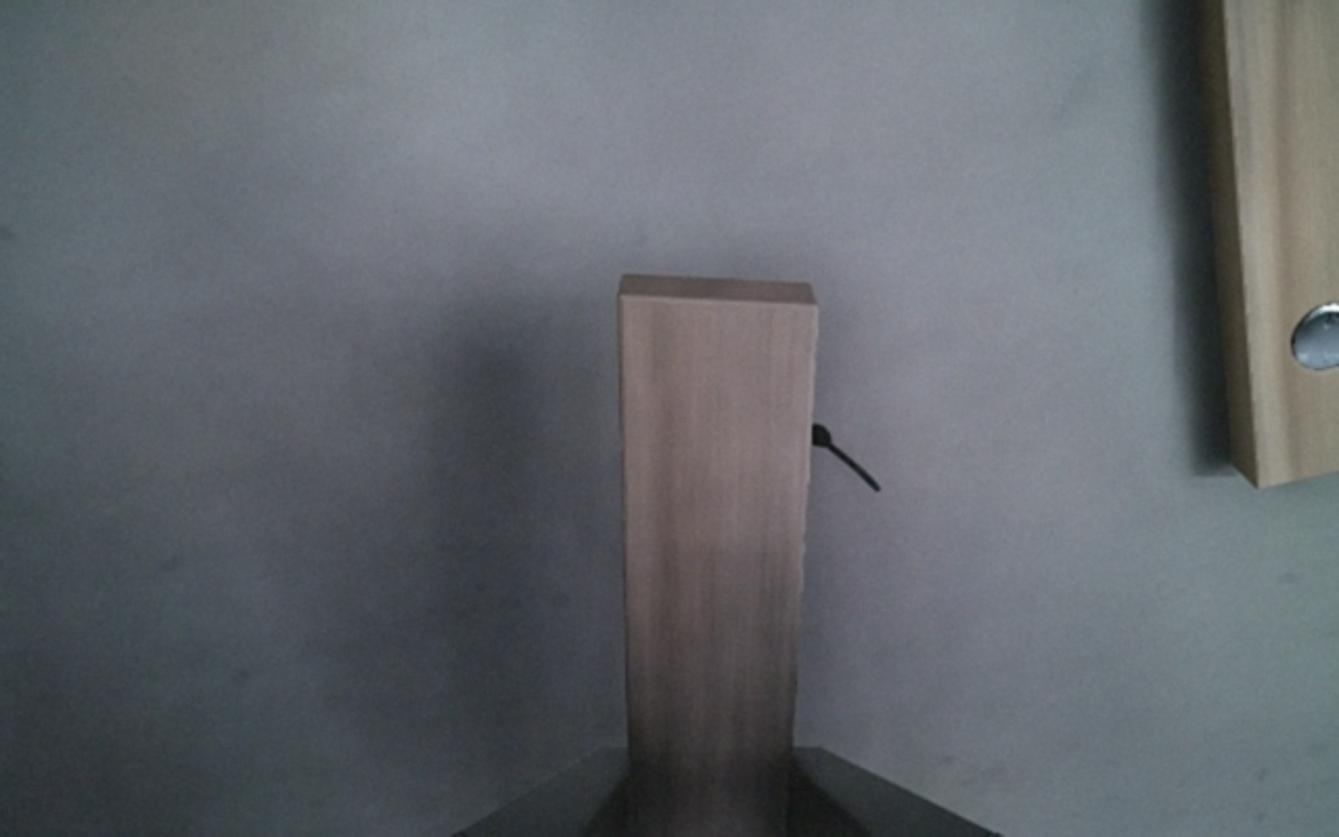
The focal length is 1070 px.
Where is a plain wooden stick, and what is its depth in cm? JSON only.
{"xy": [735, 605], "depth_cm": 10.5}
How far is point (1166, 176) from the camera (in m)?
0.120
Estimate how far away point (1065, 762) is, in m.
0.155
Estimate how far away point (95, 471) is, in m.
0.138
